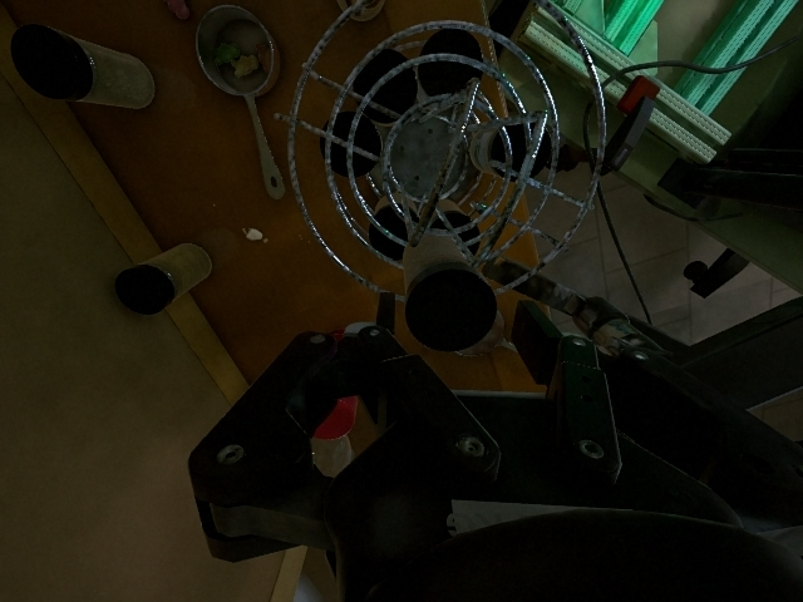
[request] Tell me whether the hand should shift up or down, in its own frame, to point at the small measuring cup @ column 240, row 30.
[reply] up
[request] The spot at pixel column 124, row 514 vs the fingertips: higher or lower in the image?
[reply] lower
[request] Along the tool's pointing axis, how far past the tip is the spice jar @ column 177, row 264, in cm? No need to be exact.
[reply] 18 cm
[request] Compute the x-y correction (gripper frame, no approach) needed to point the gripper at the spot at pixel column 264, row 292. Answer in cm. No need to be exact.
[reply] left: 18 cm, down: 8 cm
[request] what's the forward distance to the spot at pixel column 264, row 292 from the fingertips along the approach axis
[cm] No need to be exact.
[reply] 23 cm
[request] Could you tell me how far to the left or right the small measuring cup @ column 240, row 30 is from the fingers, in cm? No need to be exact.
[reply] left: 17 cm
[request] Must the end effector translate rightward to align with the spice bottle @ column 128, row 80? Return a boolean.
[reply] false
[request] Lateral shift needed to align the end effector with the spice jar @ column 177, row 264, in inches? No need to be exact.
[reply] left: 10 in
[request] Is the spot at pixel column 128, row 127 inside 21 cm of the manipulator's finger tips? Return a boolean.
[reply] false
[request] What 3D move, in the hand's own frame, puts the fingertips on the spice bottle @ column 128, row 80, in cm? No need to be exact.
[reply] left: 25 cm, up: 12 cm, forward: 19 cm
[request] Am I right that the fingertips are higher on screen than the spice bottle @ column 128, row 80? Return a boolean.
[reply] false
